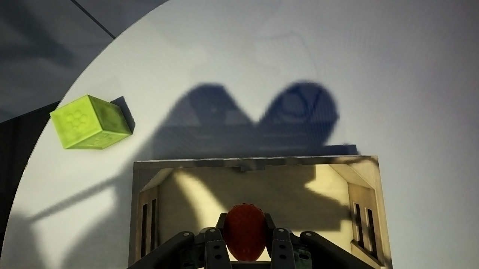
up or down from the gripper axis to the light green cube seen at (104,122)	up
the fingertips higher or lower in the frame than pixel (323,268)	higher
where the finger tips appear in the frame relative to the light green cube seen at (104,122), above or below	below
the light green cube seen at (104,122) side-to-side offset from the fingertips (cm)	left by 18.7
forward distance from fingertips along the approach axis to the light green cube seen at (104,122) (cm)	2.9
